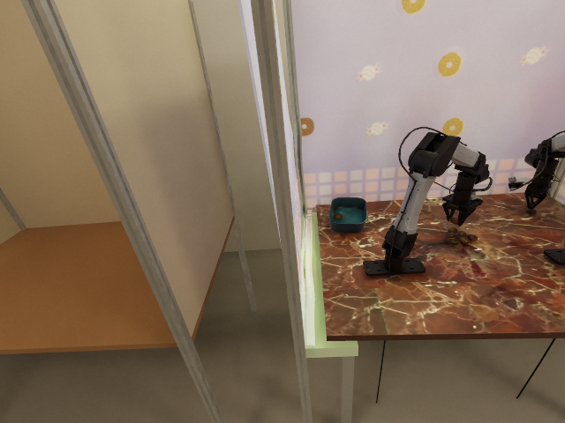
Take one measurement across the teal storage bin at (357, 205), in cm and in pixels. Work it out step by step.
Physical size ~ 17.1 cm
Edges: (328, 215), (367, 215)
Apparent size = 367 - 328 = 39 px
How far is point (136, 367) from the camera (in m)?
1.559
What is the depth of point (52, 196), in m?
1.453
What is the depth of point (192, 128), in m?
0.958
